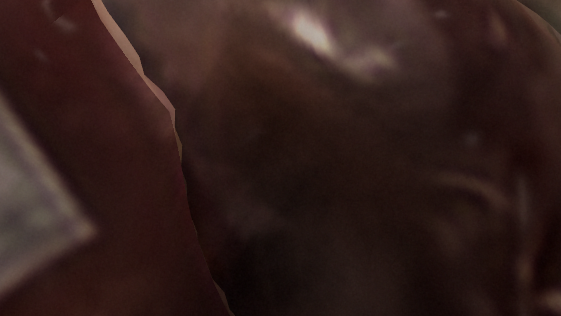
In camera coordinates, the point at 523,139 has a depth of 12.3 centimeters.
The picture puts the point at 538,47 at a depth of 12.3 centimeters.
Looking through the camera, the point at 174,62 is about 14.2 centimeters away.
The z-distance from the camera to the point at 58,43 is 9.7 centimeters.
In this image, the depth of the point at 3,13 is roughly 9.7 centimeters.
